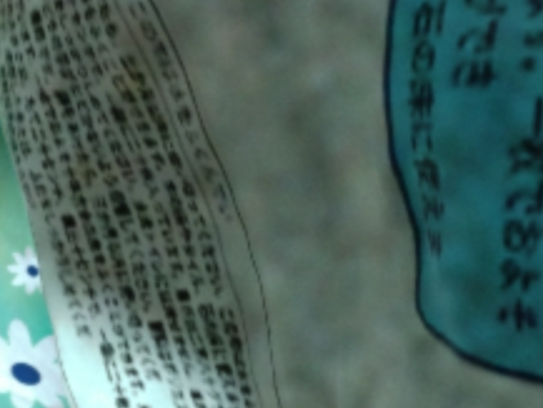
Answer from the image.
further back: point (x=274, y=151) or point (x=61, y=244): point (x=61, y=244)
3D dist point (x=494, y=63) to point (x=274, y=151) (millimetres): 31
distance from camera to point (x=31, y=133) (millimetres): 111
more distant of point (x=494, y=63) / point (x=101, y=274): point (x=101, y=274)
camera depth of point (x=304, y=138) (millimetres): 84
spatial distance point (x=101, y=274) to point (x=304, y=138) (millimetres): 37
